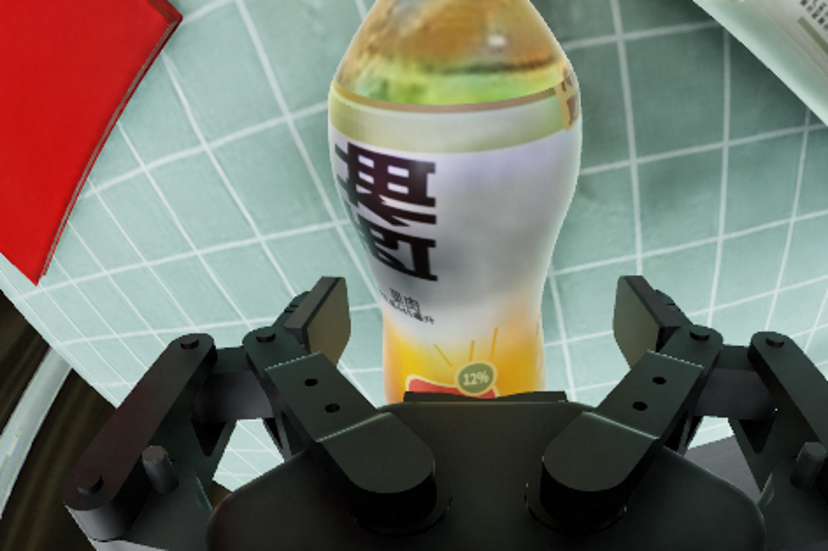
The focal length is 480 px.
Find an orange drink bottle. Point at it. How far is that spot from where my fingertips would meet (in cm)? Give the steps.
Where the fingertips would meet: at (481, 297), depth: about 15.2 cm
Orange drink bottle: at (465, 272), depth: about 11.5 cm
Forward = object depth - fingertip depth = 11.5 - 15.2 = -3.7 cm
Right of the fingertips: about -0.4 cm
Down from the fingertips: about -1.2 cm
Distance = sqrt(forward^2 + right^2 + down^2) = sqrt((-3.7)^2 + (-0.4)^2 + (-1.2)^2) = 3.9 cm
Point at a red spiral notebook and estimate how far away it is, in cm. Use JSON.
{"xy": [88, 32], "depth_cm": 12.1}
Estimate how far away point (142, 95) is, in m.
0.148
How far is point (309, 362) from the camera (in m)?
0.083
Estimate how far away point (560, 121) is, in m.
0.103
